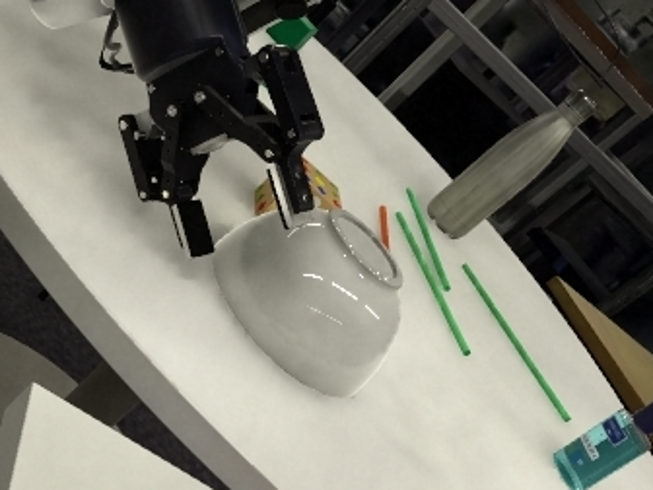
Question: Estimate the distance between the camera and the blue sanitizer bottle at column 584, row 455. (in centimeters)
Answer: 90.2 cm

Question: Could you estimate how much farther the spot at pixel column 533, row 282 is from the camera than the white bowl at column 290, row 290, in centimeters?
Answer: 92.5 cm

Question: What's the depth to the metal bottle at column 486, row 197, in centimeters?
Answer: 124.1 cm

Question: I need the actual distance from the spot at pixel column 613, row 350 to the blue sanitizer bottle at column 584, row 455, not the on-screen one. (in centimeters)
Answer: 76.6 cm

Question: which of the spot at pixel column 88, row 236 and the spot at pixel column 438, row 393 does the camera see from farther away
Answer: the spot at pixel column 438, row 393

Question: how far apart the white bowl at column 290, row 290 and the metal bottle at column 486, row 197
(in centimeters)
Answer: 69.5 cm

